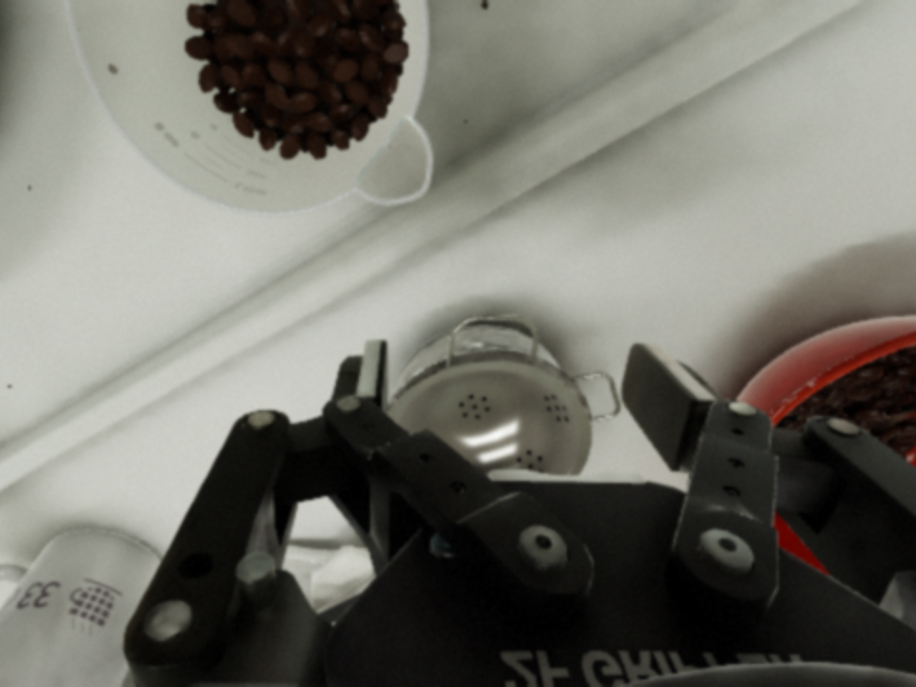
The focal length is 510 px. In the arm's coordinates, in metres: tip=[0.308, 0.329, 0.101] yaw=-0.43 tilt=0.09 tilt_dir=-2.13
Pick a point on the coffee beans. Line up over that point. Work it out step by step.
Coffee beans: pixel (289, 60)
Spot straight below the gripper: (476, 269)
Offset right in the image ≈ -0.073 m
Offset up in the image ≈ 0.084 m
Image right, in the arm's axes = (cos(yaw), sin(yaw)) = (cos(-0.43), sin(-0.43)) = (0.909, -0.417)
Image up, in the arm's axes = (-sin(yaw), cos(yaw)) = (0.417, 0.909)
Move = offset right · image right + offset up · image up = -0.073 · (0.909, -0.417) + 0.084 · (0.417, 0.909) = (-0.031, 0.107) m
New position = tip + move = (0.308, 0.329) + (-0.031, 0.107) = (0.277, 0.436) m
Length of the move = √((-0.031)² + 0.107²) = 0.111 m
Lined up already (within 0.02 m)? 0.111 ≥ 0.02, so no
